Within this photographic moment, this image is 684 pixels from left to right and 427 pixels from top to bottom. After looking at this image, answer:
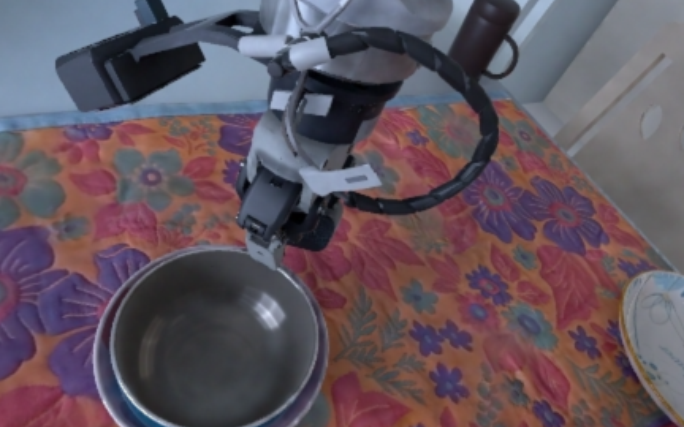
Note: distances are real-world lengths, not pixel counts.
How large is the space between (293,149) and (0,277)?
29.2 cm

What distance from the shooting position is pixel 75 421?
0.306m

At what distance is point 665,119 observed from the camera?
0.764 metres

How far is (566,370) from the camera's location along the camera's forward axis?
0.438m

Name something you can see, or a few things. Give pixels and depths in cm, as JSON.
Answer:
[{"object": "bowl", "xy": [189, 356], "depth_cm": 33.0}, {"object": "dark flask", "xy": [466, 45], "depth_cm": 68.0}]

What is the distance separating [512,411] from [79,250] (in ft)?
1.230

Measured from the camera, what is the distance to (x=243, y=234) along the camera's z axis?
431 millimetres

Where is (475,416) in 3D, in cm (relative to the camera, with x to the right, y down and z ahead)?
(10.8, 16.5, 38.6)

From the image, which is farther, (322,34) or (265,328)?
(265,328)

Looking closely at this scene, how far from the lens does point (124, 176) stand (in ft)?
1.422

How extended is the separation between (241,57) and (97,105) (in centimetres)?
40.9

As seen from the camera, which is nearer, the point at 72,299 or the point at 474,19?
the point at 72,299

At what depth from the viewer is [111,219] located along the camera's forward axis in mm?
404

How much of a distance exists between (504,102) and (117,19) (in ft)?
1.795

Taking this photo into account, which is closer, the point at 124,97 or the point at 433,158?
the point at 124,97

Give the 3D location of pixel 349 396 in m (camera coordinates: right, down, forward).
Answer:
(0.006, 0.140, 0.365)

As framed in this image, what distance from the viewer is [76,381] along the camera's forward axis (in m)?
0.318

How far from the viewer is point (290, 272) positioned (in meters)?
0.342
